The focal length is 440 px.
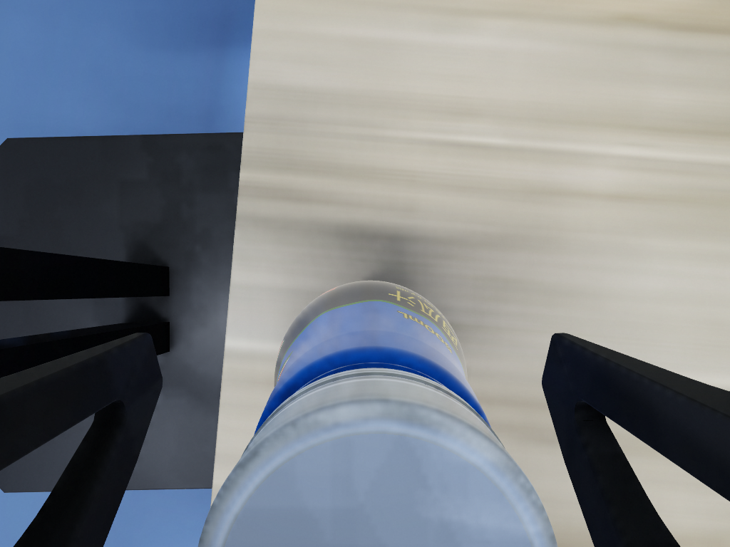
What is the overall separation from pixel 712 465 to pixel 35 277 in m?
0.545

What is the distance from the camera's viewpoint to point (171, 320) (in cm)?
74.3

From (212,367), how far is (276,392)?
28.20 inches

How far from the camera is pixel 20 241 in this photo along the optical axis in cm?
74.9

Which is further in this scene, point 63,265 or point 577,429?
point 63,265

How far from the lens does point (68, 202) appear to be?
2.465ft

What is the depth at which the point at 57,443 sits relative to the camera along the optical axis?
2.414 ft

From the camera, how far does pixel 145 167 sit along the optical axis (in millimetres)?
753

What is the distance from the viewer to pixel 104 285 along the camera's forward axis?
561mm

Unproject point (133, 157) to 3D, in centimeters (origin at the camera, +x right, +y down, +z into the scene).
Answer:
(-39.9, -20.0, 75.4)

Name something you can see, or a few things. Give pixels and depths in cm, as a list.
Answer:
- blue drink bottle (379,320): 10.7 cm

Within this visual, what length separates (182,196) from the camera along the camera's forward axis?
2.462 ft

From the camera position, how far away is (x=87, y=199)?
2.465 ft

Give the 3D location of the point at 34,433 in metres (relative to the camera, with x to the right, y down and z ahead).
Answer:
(-0.046, 0.022, 0.061)

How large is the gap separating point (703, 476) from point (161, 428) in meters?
0.818

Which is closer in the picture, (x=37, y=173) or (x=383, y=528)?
(x=383, y=528)
